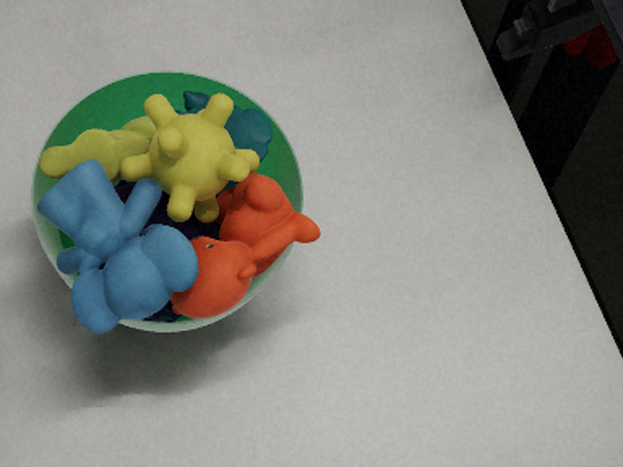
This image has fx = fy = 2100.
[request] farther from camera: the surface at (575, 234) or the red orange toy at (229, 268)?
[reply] surface at (575, 234)
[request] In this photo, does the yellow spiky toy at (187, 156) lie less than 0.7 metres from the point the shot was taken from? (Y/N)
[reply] N
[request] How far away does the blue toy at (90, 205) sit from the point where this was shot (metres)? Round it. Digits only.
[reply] 1.1
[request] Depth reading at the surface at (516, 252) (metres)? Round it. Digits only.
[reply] 1.3
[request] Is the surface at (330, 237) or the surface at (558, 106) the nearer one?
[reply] surface at (330, 237)
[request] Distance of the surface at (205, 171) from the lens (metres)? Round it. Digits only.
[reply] 1.1
